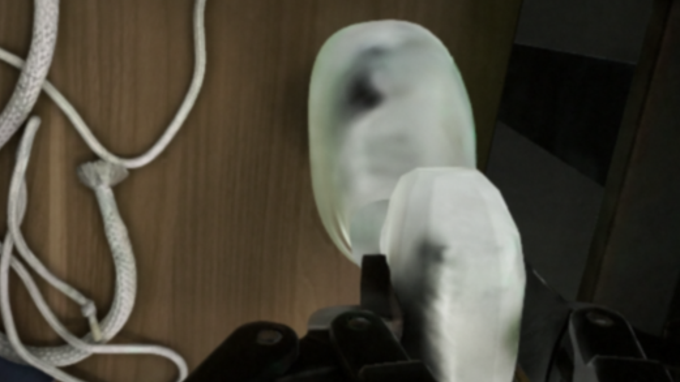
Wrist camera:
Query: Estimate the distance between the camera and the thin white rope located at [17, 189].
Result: It's 0.388 m away.
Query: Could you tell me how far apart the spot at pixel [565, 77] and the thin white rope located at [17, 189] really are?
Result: Roughly 0.481 m in a straight line.
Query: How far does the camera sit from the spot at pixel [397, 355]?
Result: 0.112 m.
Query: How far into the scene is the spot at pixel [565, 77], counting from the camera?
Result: That's 0.582 m.
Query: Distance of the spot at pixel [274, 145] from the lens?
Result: Looks like 0.409 m.
